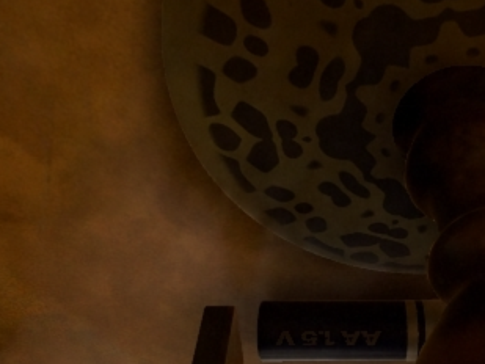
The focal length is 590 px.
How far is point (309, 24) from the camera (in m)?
0.084
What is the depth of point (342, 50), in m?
0.085
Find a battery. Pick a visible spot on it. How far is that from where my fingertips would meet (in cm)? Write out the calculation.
Where the fingertips would meet: at (380, 315), depth ≈ 14.2 cm
Battery: at (358, 339), depth ≈ 13.2 cm
Ahead = object depth − fingertip depth = 13.2 − 14.2 = -1.0 cm
Right of the fingertips ≈ -0.6 cm
Down from the fingertips ≈ 0.4 cm
Straight-line distance = √(ahead² + right² + down²) = √((-1.0)² + (-0.6)² + 0.4²) = 1.2 cm
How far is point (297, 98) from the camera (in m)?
0.091
